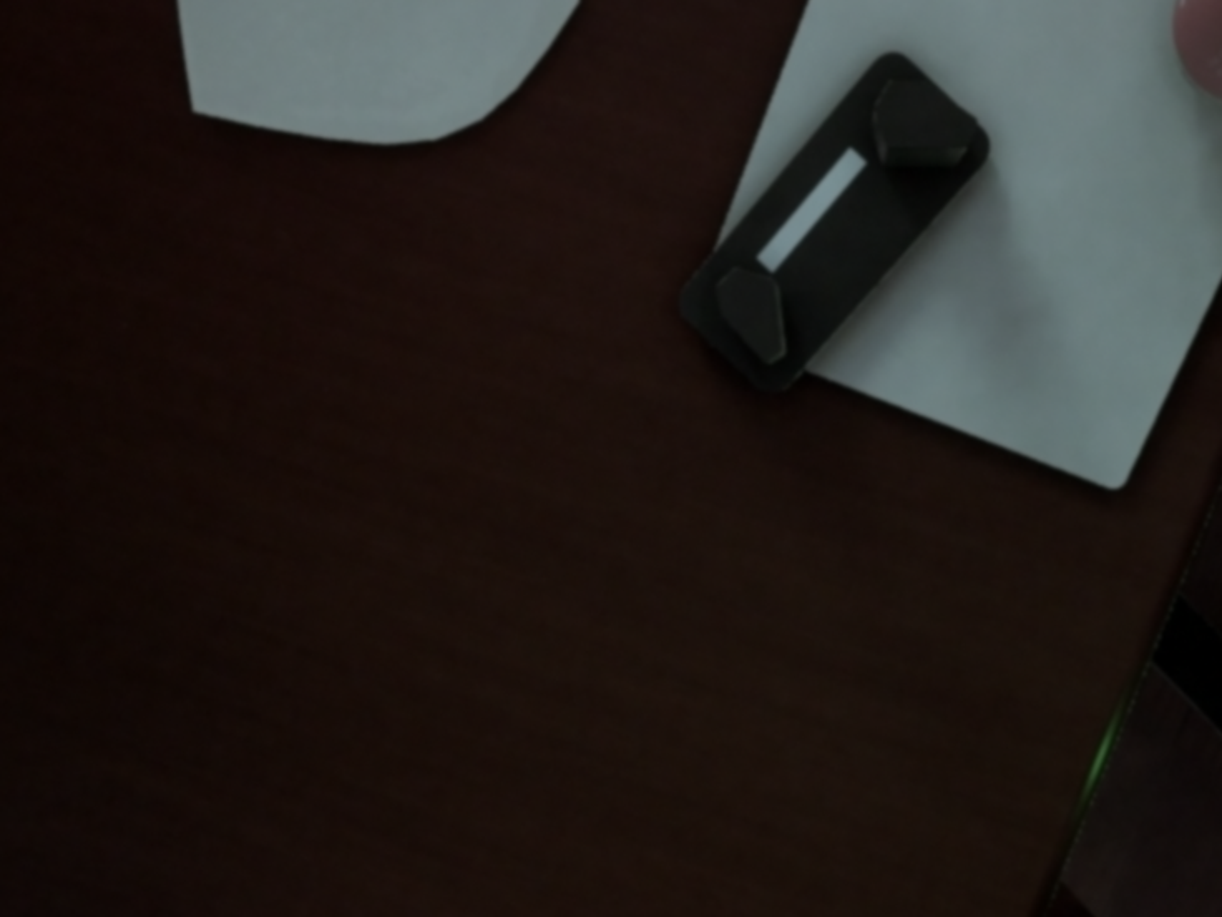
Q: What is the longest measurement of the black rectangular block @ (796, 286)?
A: 13.0 centimetres.
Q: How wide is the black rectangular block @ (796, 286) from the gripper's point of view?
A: 6.1 centimetres.
